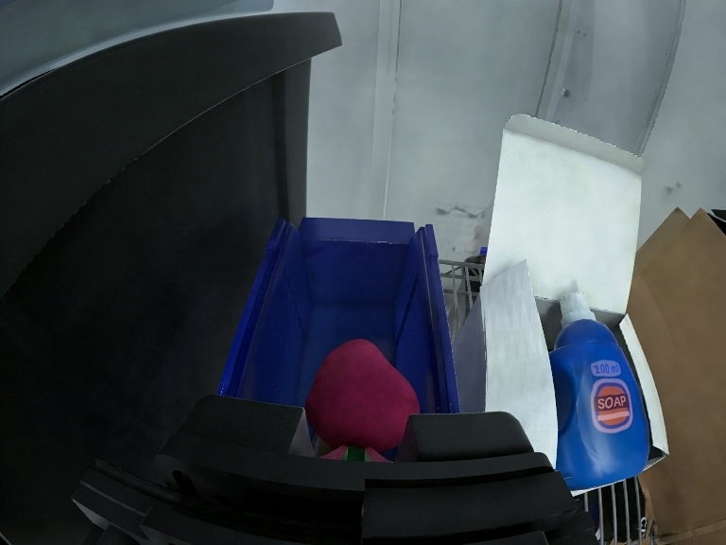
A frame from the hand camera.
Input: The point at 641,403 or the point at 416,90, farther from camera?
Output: point at 416,90
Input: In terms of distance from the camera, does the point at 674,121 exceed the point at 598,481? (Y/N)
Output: Y.
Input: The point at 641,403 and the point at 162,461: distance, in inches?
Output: 8.7
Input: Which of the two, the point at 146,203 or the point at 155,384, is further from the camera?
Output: point at 155,384
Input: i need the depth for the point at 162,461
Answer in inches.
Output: 1.3
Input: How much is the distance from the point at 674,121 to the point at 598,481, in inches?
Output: 41.2
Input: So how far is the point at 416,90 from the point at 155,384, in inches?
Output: 32.4
